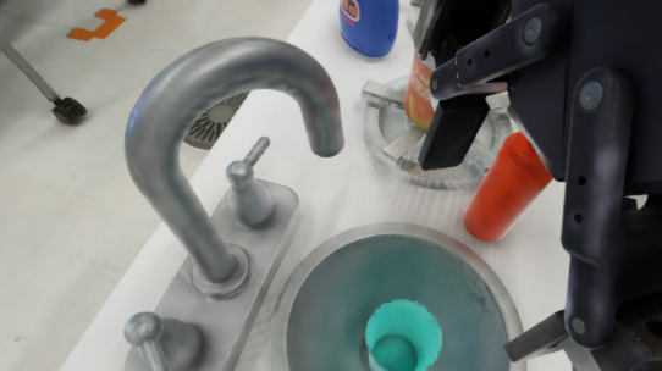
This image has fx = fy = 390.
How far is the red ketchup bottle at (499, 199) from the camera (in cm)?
25.2
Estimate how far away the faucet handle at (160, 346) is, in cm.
20.8
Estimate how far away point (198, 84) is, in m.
0.138
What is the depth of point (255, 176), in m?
0.315
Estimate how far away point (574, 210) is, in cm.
9.2
